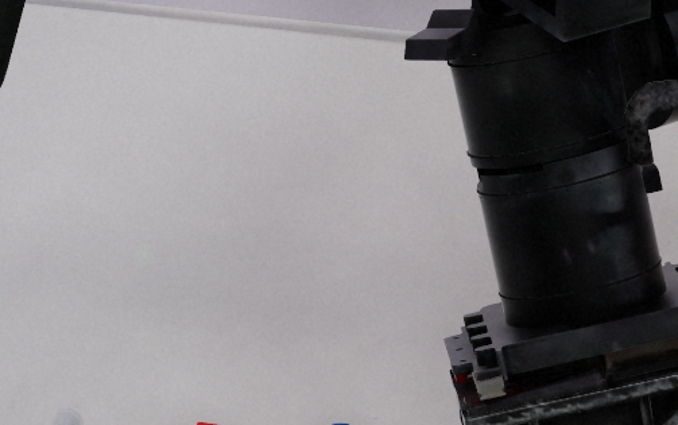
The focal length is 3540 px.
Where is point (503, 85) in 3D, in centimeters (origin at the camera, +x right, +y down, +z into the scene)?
(5.5, -4.3, 118.9)

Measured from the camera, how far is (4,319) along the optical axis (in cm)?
150.9

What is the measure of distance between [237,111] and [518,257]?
47.7 cm

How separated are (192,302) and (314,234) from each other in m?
0.077

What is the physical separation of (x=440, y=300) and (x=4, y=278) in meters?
0.189

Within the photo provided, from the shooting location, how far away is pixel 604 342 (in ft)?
3.912

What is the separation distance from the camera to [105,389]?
1.462 metres

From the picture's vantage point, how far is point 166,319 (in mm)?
1508

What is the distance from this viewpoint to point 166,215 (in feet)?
5.193

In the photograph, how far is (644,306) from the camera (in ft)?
3.944

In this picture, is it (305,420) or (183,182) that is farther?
(183,182)

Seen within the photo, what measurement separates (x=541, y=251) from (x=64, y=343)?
1.145 feet

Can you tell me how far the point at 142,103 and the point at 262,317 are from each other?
0.198m

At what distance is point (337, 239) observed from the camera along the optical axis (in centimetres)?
156.4

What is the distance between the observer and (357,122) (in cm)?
165.6

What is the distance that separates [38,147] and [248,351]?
0.200 meters

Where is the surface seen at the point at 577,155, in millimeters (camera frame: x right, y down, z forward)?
(80, -19, 1193)

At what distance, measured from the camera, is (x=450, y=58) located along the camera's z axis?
1.182 metres

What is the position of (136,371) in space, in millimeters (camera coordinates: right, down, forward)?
(-84, 66, 1473)
